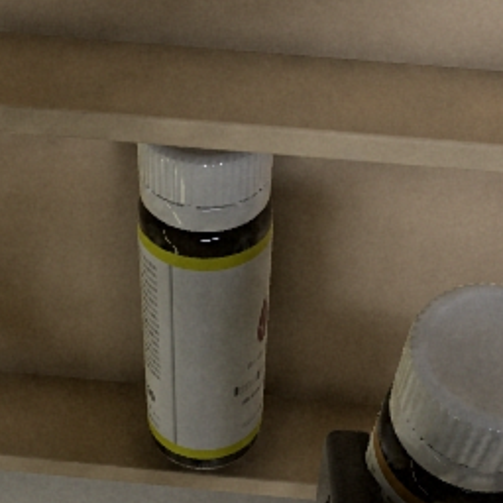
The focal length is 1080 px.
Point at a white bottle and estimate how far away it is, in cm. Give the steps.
Location: (191, 272)
Opposite edges: (143, 331), (267, 331)
Apparent size = 267 - 143 = 124 px
Real size ≈ 2.3 cm
Depth = focal length × real size / apparent size = 1080 × 2.3 / 124 = 20.0 cm
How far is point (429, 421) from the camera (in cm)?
12.8
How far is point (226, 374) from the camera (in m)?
0.203
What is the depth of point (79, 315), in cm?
22.8
